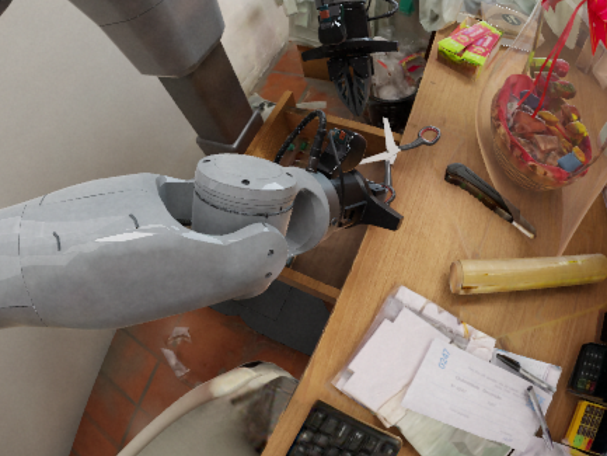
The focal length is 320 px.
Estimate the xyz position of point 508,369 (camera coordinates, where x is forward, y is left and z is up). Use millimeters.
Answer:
(335, -270, -187)

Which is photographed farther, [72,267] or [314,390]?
[314,390]

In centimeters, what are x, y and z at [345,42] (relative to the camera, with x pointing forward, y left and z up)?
(38.8, -5.8, 25.4)

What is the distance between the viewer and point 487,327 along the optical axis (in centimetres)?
36.9

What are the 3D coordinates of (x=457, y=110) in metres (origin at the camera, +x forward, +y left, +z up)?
(0.508, -0.280, 0.212)

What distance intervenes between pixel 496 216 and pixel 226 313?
93.3cm

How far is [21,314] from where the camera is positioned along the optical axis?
13.7cm

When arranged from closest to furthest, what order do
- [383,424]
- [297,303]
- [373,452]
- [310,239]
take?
[310,239], [373,452], [383,424], [297,303]

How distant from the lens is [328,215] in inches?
10.96

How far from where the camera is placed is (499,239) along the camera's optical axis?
41.0 centimetres

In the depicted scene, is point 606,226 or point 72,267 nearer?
point 72,267

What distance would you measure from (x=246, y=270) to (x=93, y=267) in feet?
0.311

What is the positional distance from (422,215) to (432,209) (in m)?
0.018

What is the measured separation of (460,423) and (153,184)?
0.424 metres

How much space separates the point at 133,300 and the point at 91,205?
0.063 m

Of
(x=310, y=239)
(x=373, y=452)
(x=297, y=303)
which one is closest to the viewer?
(x=310, y=239)

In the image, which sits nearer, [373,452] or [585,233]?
[373,452]

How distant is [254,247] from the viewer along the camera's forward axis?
20.1 cm

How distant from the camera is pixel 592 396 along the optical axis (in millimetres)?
266

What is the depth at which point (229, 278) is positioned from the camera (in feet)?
0.652

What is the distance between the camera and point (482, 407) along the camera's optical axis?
317mm

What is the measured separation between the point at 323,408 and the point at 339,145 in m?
0.312

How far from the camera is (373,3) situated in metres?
0.940
